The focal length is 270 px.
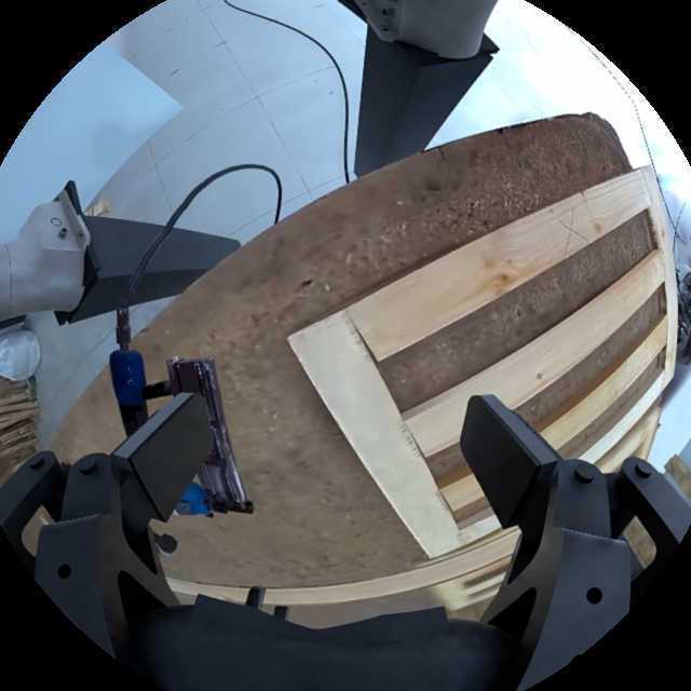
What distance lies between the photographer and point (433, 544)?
40.4 centimetres

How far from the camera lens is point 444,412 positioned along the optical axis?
1.031 ft

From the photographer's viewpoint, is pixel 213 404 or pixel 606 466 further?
pixel 606 466

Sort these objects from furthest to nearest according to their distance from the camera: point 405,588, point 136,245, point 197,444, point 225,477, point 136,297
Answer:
1. point 136,297
2. point 136,245
3. point 225,477
4. point 405,588
5. point 197,444

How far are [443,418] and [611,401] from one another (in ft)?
1.25

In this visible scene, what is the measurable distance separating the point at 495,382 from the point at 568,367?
0.458 feet

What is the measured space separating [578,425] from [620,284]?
25.4 centimetres

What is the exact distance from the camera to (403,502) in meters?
0.36

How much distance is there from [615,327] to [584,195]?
0.719 ft

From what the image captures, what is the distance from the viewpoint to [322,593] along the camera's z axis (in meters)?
0.24

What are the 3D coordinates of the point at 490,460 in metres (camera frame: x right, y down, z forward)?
(0.039, 0.031, 0.060)

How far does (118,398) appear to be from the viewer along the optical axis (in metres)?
0.28

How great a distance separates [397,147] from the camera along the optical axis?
507mm

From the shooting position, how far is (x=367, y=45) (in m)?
0.24

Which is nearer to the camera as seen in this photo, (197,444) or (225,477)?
(197,444)

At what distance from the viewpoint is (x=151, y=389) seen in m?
0.30

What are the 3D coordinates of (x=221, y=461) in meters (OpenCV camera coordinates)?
(-0.170, 0.160, 0.319)
